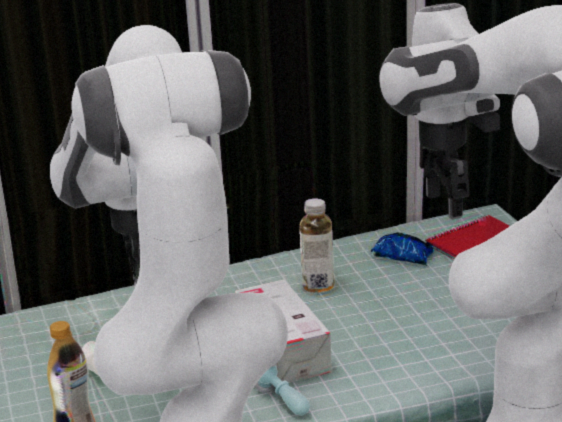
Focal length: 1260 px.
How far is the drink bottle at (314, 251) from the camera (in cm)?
247.9
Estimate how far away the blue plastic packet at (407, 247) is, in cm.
261.0
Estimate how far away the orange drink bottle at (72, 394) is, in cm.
199.5
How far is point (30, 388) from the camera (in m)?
2.199
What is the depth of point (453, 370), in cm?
216.5
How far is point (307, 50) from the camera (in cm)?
262.5
